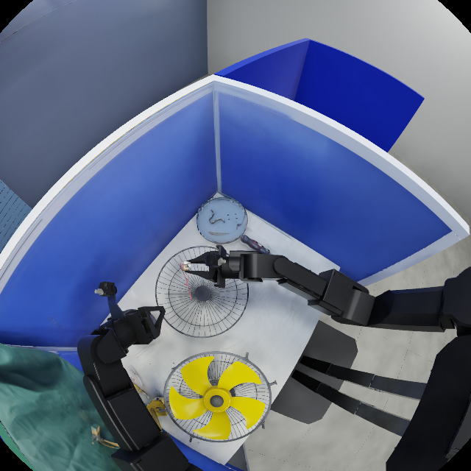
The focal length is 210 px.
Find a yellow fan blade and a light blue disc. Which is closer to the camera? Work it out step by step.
Yellow fan blade: pixel (220, 419), depth ≈ 43.2 cm
Light blue disc: pixel (229, 212), depth ≈ 83.3 cm
Comparison: 43.2 < 83.3
Closer to the camera: yellow fan blade
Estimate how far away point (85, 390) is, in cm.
34.8
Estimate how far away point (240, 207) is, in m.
0.84
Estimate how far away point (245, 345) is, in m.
0.63
